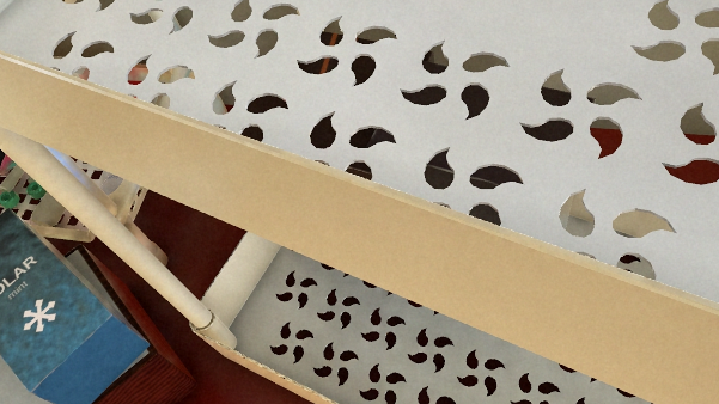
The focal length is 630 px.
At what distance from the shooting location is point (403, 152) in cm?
16.5

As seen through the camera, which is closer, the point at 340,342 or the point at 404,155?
the point at 404,155

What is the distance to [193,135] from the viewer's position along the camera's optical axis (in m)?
0.126

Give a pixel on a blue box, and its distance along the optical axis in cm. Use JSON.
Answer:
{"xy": [79, 330], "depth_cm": 33.6}

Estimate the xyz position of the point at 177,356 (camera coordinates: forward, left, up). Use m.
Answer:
(0.438, 0.127, -0.108)

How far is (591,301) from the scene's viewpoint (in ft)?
0.333

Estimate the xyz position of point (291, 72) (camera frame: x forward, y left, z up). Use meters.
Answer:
(0.189, 0.020, 0.038)

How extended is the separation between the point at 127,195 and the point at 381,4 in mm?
287

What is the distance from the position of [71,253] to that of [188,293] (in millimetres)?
111

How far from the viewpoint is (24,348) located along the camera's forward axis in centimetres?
33.5

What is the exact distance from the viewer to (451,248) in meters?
0.111

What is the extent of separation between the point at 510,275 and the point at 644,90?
83 millimetres

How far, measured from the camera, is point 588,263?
0.303 ft

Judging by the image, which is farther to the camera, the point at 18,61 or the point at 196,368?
the point at 196,368

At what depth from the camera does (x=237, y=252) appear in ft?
1.389

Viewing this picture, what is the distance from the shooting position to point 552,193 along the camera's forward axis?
151 mm

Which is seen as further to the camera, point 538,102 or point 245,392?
point 245,392
